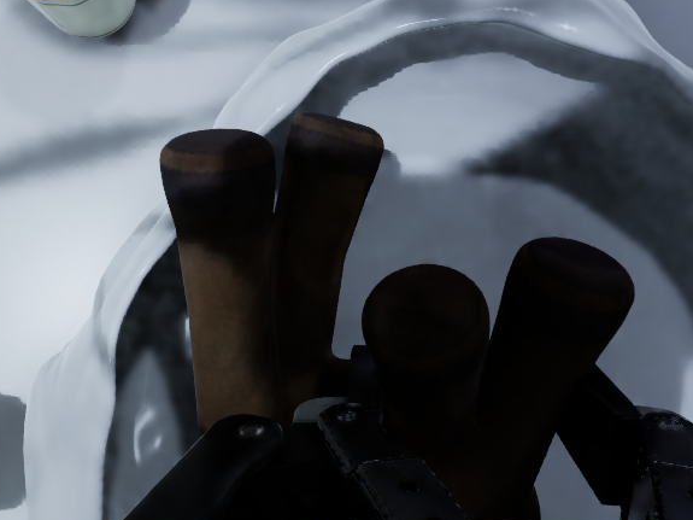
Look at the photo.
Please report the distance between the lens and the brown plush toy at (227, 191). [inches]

Around 5.6 inches

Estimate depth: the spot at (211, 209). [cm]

Around 14.4 centimeters

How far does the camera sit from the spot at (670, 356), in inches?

Around 10.3 inches

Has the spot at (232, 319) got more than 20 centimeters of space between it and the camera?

No

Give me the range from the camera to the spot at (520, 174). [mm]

Around 246 millimeters

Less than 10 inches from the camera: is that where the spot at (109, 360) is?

Yes

